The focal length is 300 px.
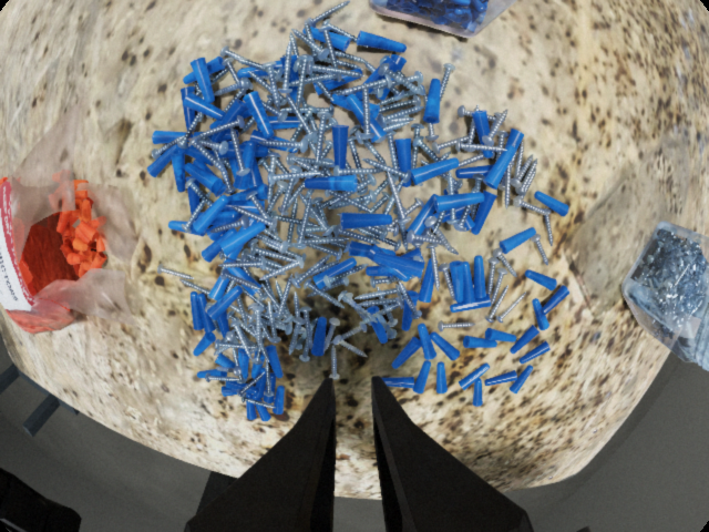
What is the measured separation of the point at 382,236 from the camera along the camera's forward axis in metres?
0.17

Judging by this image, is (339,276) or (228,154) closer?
(228,154)

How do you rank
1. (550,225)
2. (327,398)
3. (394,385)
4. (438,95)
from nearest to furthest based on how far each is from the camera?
(327,398)
(438,95)
(550,225)
(394,385)

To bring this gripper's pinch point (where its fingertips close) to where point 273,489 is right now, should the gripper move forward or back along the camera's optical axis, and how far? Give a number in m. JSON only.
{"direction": "back", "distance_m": 0.061}

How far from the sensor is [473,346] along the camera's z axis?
0.20 meters

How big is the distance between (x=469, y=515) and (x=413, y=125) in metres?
0.17

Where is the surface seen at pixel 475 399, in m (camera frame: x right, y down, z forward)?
(0.102, 0.113, 0.223)

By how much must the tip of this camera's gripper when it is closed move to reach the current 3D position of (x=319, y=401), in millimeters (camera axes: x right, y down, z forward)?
(-10, -5, -23)

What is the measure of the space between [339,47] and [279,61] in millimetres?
34

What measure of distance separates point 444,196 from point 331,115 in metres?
0.08

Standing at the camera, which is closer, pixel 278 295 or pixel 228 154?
pixel 228 154

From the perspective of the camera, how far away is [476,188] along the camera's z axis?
15.7 cm

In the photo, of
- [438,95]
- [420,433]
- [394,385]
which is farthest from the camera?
[394,385]

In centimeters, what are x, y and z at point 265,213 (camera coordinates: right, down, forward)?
(-5.1, -3.0, 16.4)

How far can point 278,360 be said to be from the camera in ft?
0.68

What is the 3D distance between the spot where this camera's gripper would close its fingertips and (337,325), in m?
0.09

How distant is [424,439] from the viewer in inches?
2.40

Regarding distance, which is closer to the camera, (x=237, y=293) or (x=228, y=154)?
(x=228, y=154)

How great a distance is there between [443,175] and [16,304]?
13.30 inches

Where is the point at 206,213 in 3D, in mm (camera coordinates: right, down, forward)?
(-85, -30, 157)

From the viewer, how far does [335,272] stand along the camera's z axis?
181 mm

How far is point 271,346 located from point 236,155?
132mm

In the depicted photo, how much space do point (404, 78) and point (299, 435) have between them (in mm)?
164

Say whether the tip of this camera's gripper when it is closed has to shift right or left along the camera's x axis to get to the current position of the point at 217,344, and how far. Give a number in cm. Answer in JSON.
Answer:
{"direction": "left", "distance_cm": 9.6}

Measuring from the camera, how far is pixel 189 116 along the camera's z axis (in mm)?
147

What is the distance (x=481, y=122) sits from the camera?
14.3 centimetres

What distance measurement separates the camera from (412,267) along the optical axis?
0.521 ft
